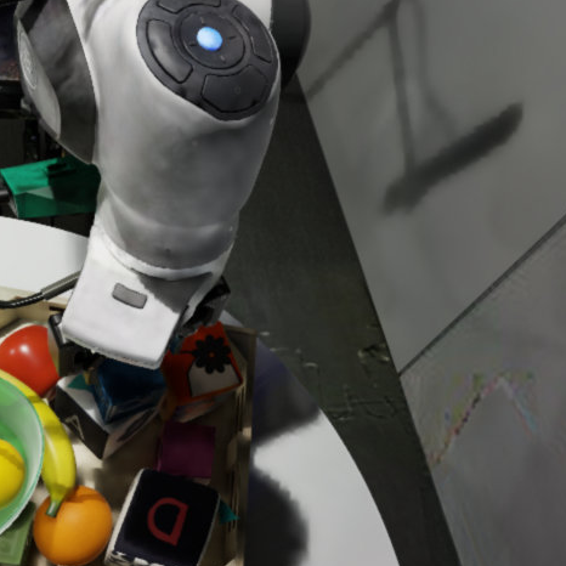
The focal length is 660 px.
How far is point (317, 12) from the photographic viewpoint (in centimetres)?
202.6

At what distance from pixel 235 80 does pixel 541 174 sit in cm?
104.1

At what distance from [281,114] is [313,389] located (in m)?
0.92

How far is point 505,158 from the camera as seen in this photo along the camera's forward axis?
4.246ft

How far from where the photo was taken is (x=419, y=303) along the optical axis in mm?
1600

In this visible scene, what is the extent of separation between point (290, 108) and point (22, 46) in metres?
1.81

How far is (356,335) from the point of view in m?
1.75

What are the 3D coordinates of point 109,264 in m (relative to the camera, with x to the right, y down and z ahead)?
(-0.102, -0.011, 0.387)

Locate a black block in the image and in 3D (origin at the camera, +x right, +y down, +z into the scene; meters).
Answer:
(171, 531), at (-0.098, 0.220, 0.583)

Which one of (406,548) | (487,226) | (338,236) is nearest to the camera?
(487,226)

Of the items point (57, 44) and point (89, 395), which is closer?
point (57, 44)

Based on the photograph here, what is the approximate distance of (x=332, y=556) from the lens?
70.1 centimetres

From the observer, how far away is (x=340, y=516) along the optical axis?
0.73m

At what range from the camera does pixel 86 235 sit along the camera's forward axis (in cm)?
166.8

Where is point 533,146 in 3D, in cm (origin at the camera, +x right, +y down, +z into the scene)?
(45.4, -24.8, 122.4)

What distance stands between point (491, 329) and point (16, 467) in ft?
3.42

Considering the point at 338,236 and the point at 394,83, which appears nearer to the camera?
the point at 394,83

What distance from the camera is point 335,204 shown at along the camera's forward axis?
6.451 feet
